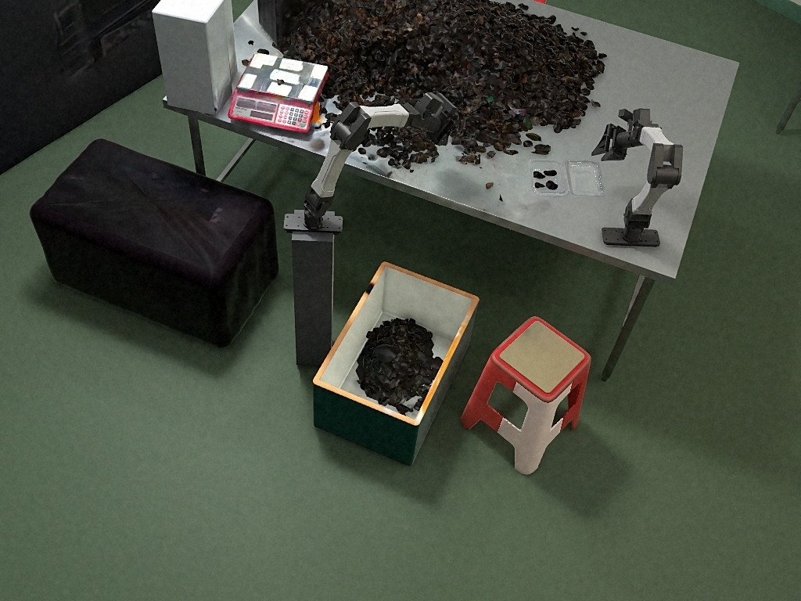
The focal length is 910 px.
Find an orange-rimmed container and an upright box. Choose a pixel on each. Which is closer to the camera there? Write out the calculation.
Orange-rimmed container: pixel (401, 359), depth: about 368.7 cm
Upright box: pixel (188, 82), depth: about 334.7 cm
Depths: 334.7 < 368.7
Answer: upright box
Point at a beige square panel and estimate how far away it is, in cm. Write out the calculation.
Pixel: (539, 357)
Opposite edges: (517, 337), (567, 375)
Apparent size = sqrt((567 - 517)^2 + (375 - 337)^2) = 63 px
True size: about 22.3 cm
Distance = focal length * true size / apparent size = 910 * 22.3 / 63 = 322.1 cm
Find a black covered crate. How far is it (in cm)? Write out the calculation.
Pixel: (174, 232)
Opposite edges: (44, 193), (270, 284)
Apparent size = sqrt((270 - 44)^2 + (284 - 193)^2) = 244 px
True size: about 95.8 cm
Distance = focal length * true size / apparent size = 910 * 95.8 / 244 = 357.3 cm
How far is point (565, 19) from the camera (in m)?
3.972
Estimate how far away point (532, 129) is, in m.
3.530
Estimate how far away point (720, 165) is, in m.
4.626
